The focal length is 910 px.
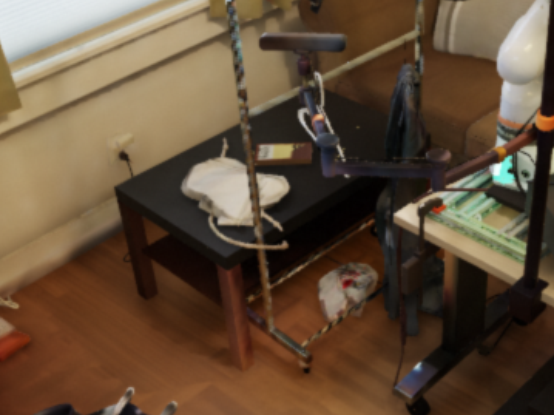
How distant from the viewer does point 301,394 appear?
2.729 m

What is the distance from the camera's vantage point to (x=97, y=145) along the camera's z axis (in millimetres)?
3294

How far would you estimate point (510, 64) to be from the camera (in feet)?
6.496

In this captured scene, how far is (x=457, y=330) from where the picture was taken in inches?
101.49

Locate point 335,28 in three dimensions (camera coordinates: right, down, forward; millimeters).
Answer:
(218, -659, 3351)

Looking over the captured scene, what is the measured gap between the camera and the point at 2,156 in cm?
303.0

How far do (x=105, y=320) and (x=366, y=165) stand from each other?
169.4cm

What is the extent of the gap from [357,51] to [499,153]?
1.850 meters

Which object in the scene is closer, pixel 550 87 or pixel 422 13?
pixel 550 87

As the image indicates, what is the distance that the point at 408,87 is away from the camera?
8.413ft

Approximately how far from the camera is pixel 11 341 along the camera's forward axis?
2.999 meters

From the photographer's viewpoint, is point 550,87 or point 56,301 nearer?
point 550,87

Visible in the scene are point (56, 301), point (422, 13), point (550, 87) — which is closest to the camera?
point (550, 87)

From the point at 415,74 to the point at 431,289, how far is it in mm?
737

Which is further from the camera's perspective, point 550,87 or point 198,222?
point 198,222

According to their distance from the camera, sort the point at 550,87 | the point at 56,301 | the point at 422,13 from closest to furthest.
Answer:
the point at 550,87
the point at 422,13
the point at 56,301

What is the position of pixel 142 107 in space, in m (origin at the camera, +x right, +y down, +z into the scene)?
(-0.491, -0.368, 3.377)

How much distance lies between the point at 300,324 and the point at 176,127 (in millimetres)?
999

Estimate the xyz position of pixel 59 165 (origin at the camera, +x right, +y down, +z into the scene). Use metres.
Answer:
(-0.755, -0.144, 3.206)

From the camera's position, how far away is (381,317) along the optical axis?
2.981m

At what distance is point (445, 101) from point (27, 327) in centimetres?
163.8

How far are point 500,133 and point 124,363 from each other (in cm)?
143.0

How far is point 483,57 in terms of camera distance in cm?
344.4
